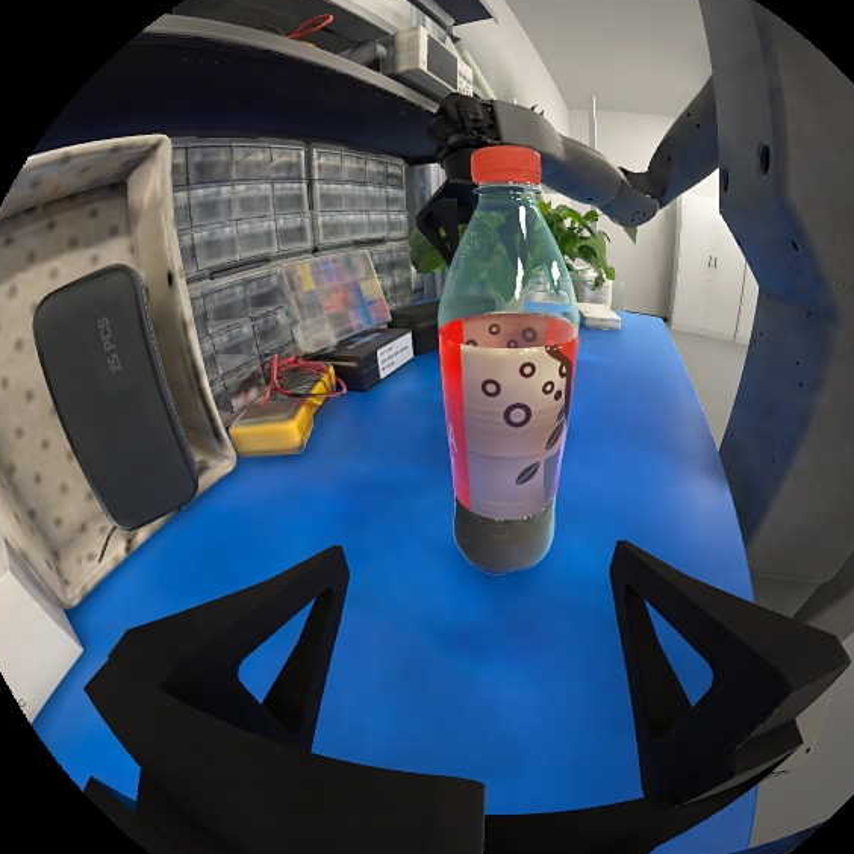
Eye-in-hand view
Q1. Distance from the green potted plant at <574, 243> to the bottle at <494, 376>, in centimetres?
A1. 68 centimetres

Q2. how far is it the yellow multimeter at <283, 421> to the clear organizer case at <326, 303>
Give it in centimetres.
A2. 22 centimetres

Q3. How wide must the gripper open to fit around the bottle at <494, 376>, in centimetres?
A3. 6 centimetres

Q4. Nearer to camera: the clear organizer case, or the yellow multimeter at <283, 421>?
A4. The yellow multimeter

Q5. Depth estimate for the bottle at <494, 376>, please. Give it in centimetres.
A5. 14 centimetres

